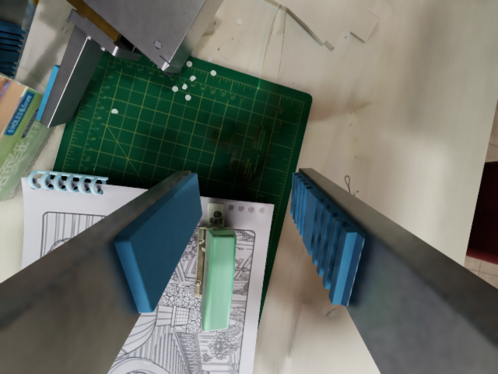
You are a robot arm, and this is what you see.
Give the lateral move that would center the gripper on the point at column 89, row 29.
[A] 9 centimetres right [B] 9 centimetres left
B
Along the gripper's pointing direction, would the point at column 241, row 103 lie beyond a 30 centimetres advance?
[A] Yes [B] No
B
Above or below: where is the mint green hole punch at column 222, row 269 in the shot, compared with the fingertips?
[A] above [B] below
B
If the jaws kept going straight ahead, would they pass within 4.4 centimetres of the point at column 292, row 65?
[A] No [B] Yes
A
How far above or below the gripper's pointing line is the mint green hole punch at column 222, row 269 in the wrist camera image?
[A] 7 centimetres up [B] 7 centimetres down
B
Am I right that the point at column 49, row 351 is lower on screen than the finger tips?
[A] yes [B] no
A
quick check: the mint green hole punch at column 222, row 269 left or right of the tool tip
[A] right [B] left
B
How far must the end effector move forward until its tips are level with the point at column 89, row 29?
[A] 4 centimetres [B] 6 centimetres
B
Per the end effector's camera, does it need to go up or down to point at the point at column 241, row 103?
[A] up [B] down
A
